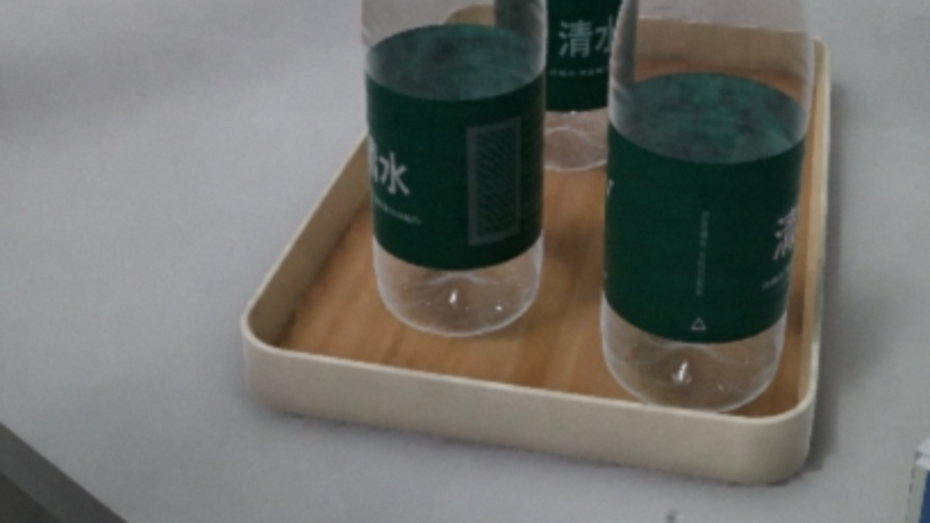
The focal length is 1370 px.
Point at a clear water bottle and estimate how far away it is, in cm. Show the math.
Location: (696, 17)
Opposite edges: (607, 141), (804, 150)
Size in pixels = √((804 − 607)² + (150 − 141)²) = 197 px
True size ≈ 5.8 cm
Distance from the camera = focal length × true size / size in pixels = 1370 × 5.8 / 197 = 40.3 cm
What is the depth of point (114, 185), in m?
0.579
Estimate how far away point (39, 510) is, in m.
1.147
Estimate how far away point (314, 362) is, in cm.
43.2
